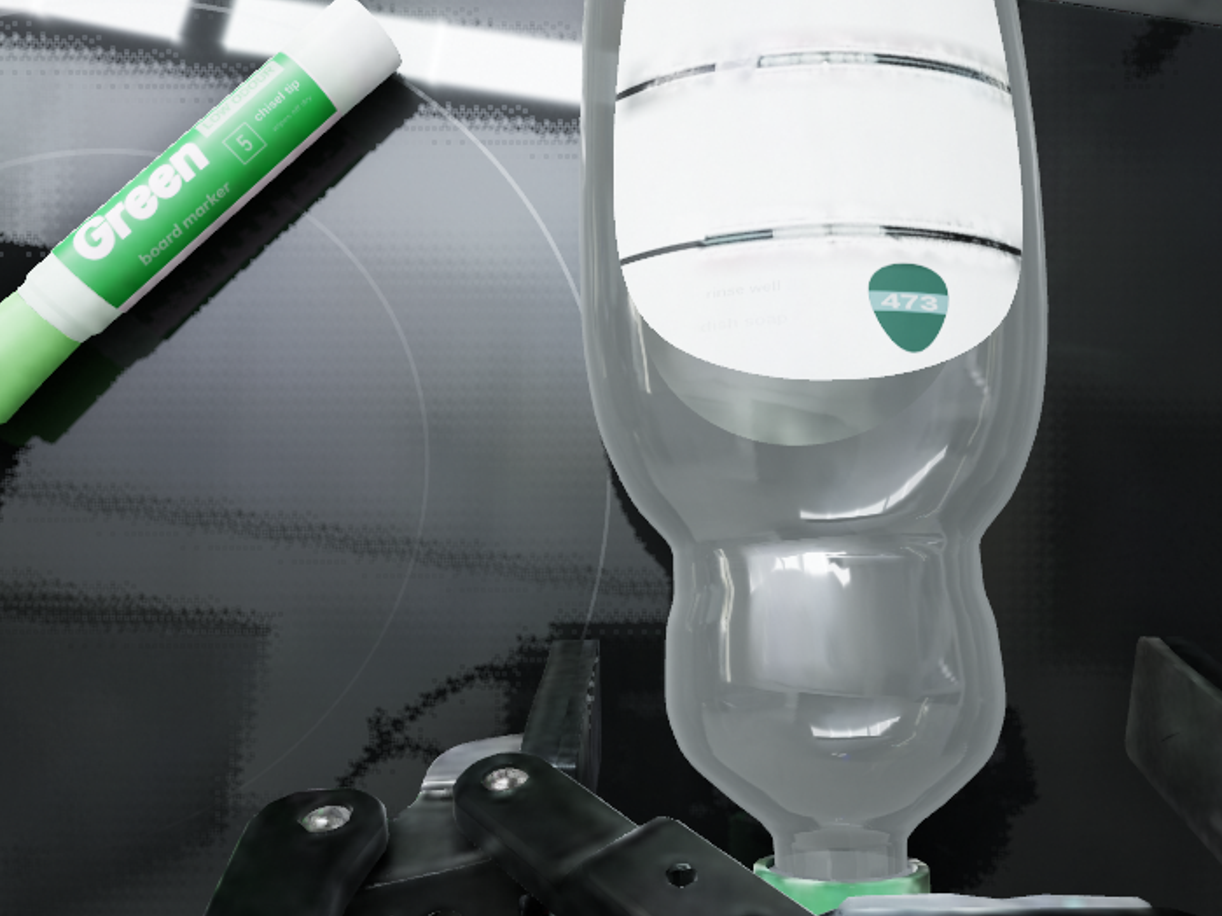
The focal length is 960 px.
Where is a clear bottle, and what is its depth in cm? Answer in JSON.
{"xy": [813, 518], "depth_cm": 15.6}
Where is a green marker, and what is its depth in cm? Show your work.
Location: (95, 264)
Opposite edges: (45, 319), (379, 24)
Apparent span = √((379 - 45)² + (319 - 24)²) = 446 px
True span ≈ 9.3 cm
Distance from the camera = focal length · true span / apparent span = 960 · 9.3 / 446 = 20.0 cm
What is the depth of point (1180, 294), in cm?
21.7
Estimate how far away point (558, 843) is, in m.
0.097
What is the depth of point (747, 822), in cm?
19.2
